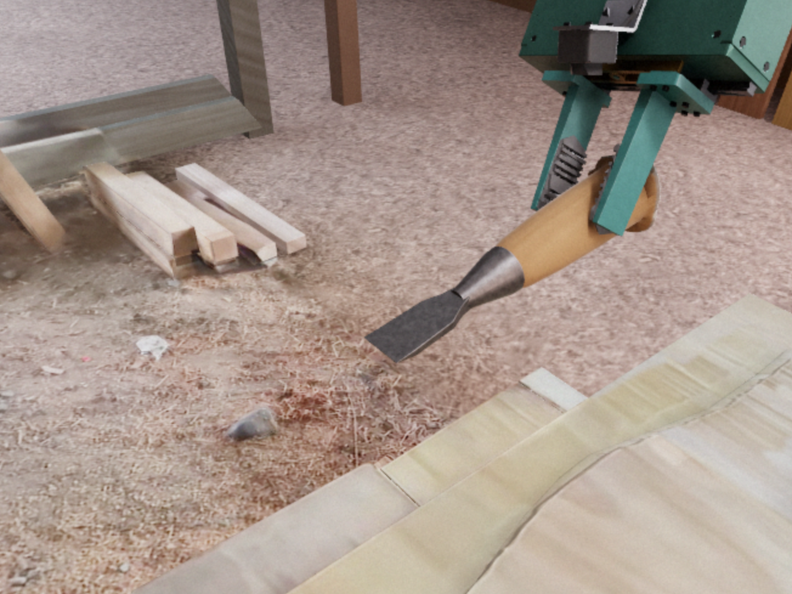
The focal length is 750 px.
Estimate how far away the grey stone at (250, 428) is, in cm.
144.9
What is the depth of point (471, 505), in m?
0.388
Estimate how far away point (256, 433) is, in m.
1.473
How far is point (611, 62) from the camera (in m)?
0.400
